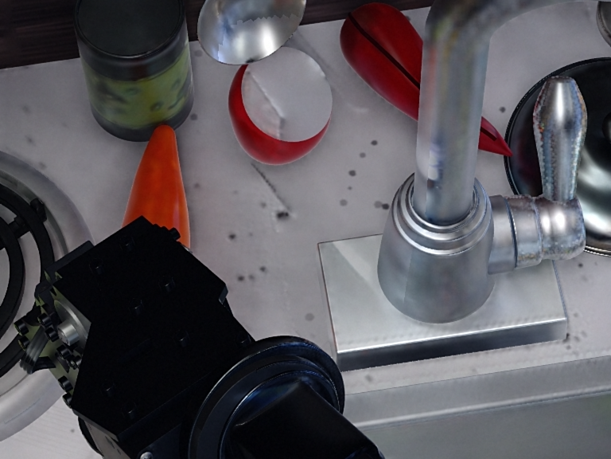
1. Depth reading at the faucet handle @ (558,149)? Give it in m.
0.833
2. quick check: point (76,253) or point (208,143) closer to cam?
point (76,253)
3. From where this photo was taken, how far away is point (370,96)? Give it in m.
0.926
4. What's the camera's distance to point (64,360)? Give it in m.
0.662
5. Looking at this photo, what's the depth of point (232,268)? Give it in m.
0.890
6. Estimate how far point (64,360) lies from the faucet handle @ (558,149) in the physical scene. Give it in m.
0.249
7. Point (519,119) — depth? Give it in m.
0.914
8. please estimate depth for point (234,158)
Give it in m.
0.913
